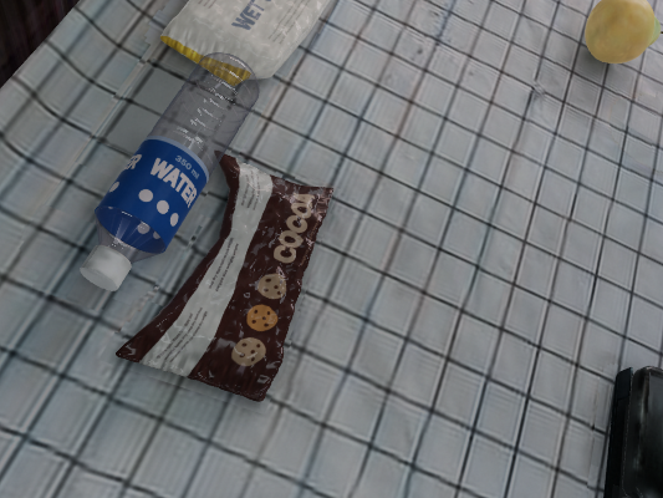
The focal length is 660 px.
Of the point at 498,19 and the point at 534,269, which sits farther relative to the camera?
the point at 498,19

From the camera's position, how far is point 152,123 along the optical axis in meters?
0.59

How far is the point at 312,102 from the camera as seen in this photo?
0.64m

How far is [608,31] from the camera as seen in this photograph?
0.70m

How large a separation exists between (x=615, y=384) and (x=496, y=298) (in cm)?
12.7

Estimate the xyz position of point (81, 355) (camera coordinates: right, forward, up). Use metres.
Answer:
(-0.186, 0.490, -0.079)

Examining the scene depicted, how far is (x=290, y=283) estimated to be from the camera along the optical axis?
1.749 ft

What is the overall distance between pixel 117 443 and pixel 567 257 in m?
0.43

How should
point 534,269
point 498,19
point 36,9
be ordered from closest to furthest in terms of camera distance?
point 534,269 → point 36,9 → point 498,19

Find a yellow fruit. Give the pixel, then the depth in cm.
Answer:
[637, 31], 69.2 cm

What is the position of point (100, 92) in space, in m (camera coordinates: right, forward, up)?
(-0.206, 0.587, 0.139)

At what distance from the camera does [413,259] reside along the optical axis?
587 millimetres

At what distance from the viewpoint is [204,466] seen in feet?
1.56

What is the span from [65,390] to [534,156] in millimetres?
485

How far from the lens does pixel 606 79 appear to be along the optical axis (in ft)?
2.43

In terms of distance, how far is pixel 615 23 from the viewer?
69.5 centimetres

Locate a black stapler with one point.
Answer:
[642,391]

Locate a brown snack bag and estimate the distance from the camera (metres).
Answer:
(271, 214), 0.553 metres

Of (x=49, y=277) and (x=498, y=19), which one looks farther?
(x=498, y=19)

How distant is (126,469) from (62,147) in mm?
271

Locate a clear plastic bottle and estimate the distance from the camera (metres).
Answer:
(227,82), 0.553 metres
